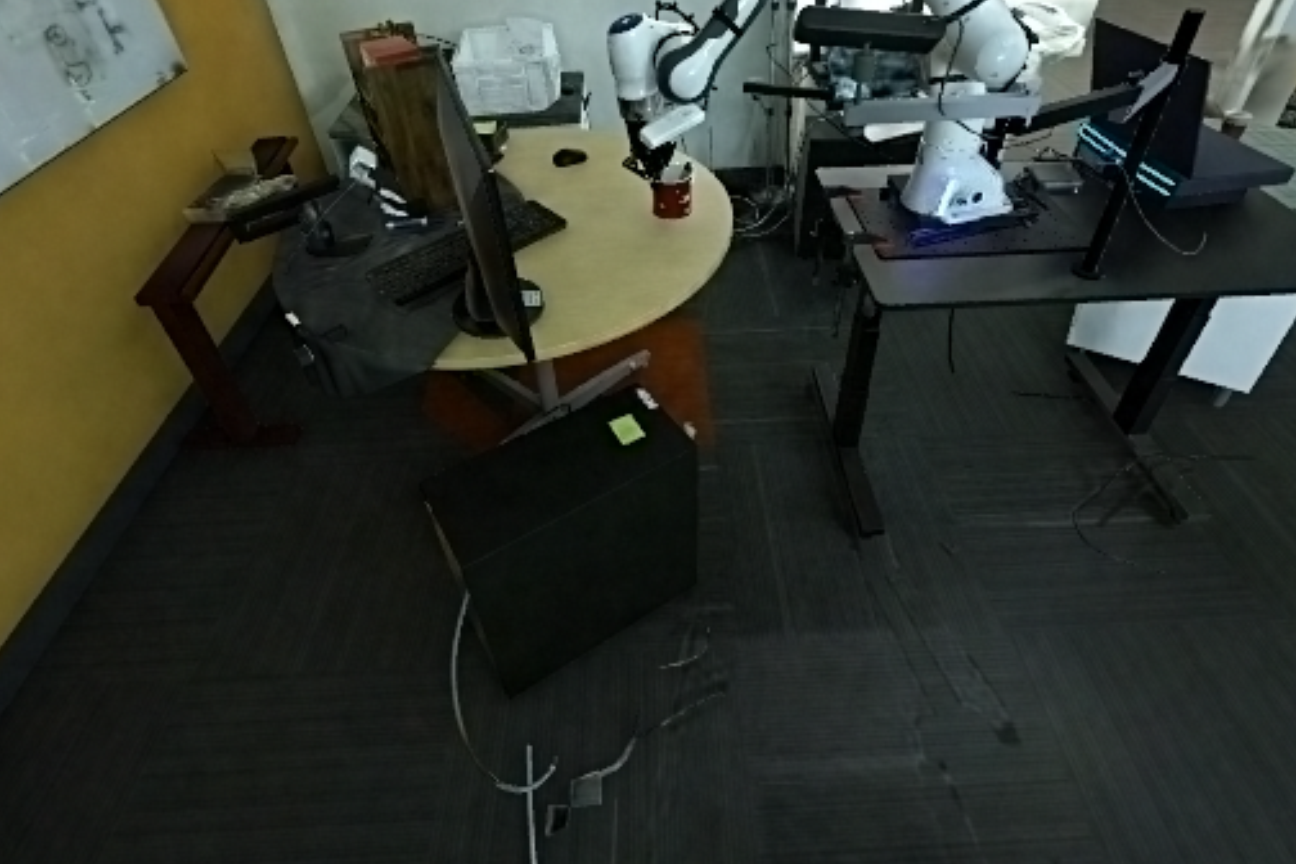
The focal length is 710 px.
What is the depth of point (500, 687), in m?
1.537
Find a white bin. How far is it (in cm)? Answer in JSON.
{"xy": [523, 65], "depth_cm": 253.1}
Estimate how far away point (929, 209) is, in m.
1.475
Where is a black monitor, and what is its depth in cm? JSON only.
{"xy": [505, 312], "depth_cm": 113.3}
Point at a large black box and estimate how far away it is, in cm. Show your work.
Pixel: (590, 520)
Opposite edges: (460, 591), (699, 482)
Span in the image = √((699 - 460)² + (591 - 482)²) = 263 px
Actual span ≈ 50.8 cm
Depth = focal length × actual span / span in the image = 710 × 50.8 / 263 = 137.1 cm
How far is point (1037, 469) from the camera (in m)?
1.960
